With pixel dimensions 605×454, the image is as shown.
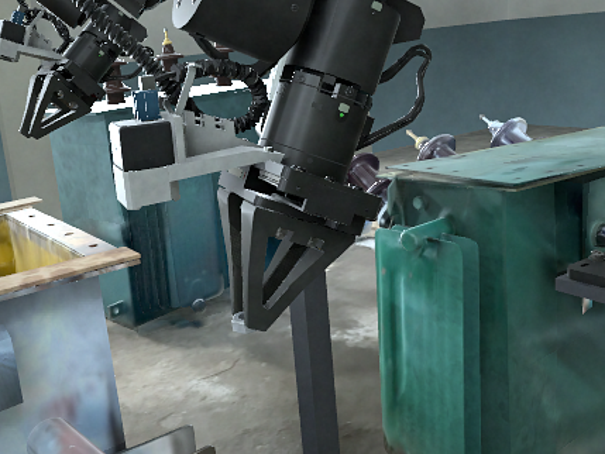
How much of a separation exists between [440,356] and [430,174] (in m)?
0.382

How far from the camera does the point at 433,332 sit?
61.77 inches

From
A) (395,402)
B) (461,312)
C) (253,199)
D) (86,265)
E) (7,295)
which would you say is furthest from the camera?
(395,402)

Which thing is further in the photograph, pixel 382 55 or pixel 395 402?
pixel 395 402

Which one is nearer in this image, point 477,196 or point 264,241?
point 264,241

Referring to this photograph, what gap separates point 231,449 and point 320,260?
1.844 meters

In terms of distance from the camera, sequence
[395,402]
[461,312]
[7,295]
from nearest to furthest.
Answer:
[7,295] < [461,312] < [395,402]

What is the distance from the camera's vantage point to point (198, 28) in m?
0.386

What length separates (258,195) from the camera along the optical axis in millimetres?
408

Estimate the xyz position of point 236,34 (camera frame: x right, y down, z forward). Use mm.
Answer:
(-36, -103, 389)

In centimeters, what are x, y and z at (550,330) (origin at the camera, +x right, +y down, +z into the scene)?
(54.0, 22.5, 165.0)

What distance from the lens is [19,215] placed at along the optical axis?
1003 millimetres

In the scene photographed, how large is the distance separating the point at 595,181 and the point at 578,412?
58.7 centimetres

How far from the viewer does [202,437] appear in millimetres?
2220

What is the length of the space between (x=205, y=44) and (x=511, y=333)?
49.60 inches

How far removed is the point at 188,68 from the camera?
0.394 meters

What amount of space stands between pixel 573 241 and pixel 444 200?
0.275 metres

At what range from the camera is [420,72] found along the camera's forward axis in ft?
1.520

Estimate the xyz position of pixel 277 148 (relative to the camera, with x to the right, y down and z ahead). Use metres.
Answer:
(-0.015, -0.045, 0.420)

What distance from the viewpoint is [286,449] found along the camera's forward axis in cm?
214.5

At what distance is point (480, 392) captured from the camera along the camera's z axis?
1.595 meters

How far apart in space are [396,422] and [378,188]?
554 mm

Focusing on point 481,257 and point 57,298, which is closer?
point 57,298
